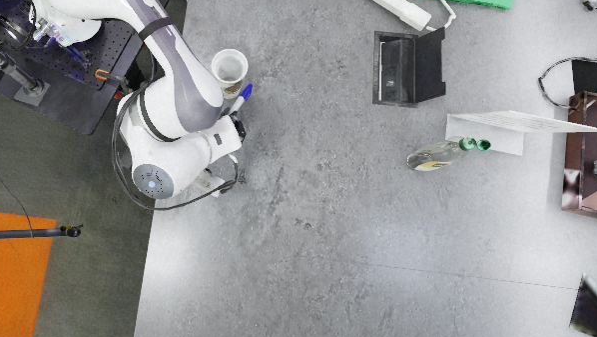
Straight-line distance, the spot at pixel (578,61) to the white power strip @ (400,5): 54.2 centimetres.
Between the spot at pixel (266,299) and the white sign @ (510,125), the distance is 78.1 centimetres.
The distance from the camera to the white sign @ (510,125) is 114.6 centimetres.
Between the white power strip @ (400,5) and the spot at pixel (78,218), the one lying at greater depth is the spot at pixel (78,218).
